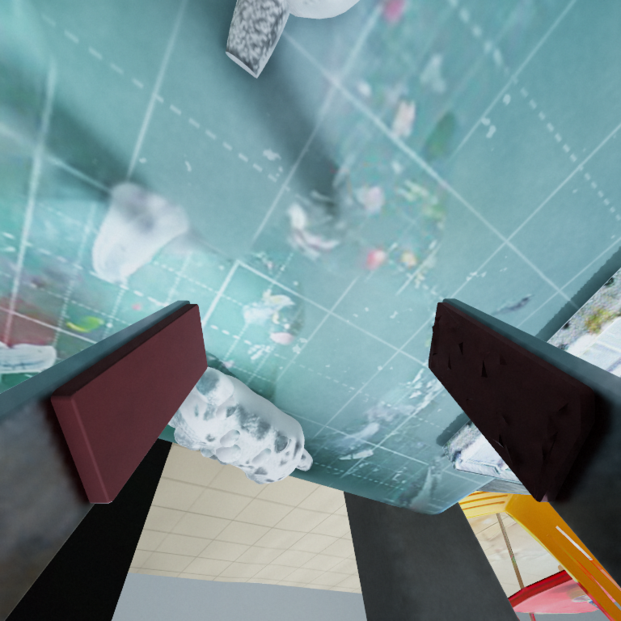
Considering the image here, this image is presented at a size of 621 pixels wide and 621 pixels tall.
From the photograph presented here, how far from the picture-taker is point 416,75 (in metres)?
0.091

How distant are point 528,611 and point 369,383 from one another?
1887mm

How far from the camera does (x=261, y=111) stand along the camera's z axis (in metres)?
0.092

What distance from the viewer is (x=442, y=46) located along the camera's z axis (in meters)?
0.088

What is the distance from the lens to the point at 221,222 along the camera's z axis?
10.8 cm

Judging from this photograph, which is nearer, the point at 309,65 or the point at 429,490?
the point at 309,65

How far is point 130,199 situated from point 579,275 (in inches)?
8.44

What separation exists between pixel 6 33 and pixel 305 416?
0.197 meters

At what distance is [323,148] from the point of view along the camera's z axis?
0.099 meters

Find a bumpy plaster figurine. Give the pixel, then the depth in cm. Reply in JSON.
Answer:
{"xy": [219, 398], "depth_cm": 13.2}

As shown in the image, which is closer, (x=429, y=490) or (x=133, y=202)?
(x=133, y=202)

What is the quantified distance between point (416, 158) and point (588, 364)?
3.65 inches

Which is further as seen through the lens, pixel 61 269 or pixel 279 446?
pixel 279 446

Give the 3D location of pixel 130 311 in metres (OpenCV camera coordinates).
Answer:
(-0.085, 0.001, 0.124)

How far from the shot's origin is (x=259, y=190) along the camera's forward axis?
104 mm

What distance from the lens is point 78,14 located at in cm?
7.7

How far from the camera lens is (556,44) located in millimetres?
90

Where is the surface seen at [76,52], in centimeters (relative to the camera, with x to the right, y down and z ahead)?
(-7.2, -7.9, 8.0)
